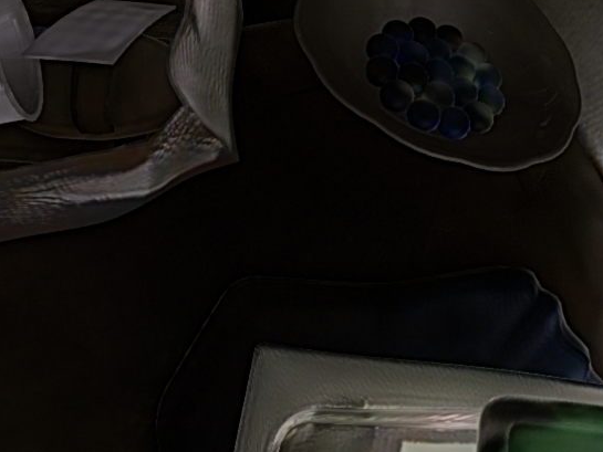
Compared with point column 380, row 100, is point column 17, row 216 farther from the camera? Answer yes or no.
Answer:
no
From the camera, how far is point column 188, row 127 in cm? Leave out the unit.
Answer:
24.4
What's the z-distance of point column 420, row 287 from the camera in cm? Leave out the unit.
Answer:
27.3
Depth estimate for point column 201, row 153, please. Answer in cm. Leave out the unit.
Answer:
27.2
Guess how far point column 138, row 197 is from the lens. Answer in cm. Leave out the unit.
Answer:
27.1
